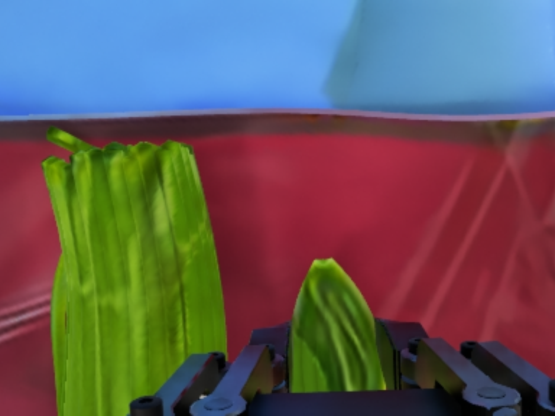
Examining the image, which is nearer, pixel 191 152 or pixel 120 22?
pixel 191 152

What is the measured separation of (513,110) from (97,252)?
0.551ft

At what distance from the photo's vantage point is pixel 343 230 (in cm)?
24.4

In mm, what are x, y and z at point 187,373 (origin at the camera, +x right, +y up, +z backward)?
(-20, -36, -139)

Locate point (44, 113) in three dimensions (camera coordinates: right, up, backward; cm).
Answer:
(-9.4, 3.8, -25.9)

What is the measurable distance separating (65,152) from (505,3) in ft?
0.60

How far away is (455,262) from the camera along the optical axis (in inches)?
9.19

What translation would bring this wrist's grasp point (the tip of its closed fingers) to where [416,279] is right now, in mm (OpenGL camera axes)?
(33, 16, -6)

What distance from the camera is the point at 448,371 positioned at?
0.435 feet

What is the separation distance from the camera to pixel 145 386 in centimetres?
20.9

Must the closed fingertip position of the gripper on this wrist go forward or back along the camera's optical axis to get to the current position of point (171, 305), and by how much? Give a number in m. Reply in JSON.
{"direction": "back", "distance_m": 0.021}

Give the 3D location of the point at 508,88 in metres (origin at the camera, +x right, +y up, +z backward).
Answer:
(0.093, 0.048, -0.249)

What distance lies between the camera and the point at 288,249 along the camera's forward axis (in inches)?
9.75

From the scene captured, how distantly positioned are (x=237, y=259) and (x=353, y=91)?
0.08 meters

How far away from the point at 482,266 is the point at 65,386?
0.504 feet

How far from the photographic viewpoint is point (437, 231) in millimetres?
236

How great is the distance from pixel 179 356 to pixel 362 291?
0.07 metres

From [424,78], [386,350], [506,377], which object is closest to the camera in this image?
[506,377]

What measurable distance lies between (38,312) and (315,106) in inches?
5.42

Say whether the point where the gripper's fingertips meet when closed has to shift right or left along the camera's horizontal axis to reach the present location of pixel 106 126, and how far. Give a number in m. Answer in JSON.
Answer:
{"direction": "left", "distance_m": 0.088}

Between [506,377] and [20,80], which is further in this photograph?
[20,80]

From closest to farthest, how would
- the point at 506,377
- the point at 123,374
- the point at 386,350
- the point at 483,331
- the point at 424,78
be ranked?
1. the point at 506,377
2. the point at 386,350
3. the point at 123,374
4. the point at 483,331
5. the point at 424,78

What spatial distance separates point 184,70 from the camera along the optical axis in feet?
0.83

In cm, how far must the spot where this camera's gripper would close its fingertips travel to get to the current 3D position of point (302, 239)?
3.6

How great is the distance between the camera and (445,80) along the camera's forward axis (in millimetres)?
249

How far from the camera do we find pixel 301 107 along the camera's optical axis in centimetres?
25.4
